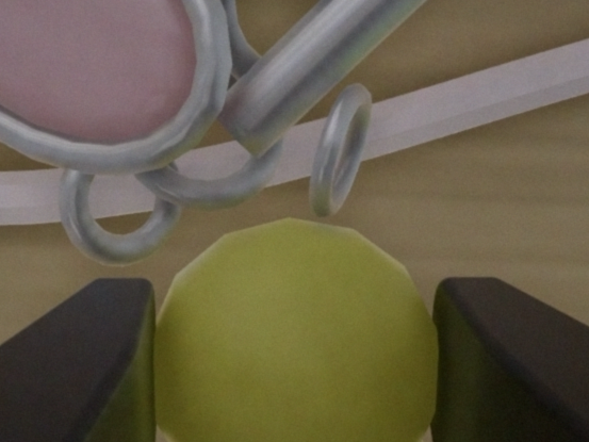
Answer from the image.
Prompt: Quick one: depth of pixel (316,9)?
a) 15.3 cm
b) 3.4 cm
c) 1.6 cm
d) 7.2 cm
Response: d) 7.2 cm

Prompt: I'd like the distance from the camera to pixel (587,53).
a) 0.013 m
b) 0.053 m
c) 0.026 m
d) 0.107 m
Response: d) 0.107 m

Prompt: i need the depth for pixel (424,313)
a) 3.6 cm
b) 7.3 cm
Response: b) 7.3 cm

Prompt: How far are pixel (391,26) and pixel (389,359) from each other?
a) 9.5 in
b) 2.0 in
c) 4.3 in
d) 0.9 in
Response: d) 0.9 in

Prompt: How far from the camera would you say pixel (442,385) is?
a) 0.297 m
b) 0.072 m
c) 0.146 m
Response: b) 0.072 m

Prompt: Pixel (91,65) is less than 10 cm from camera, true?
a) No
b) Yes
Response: b) Yes

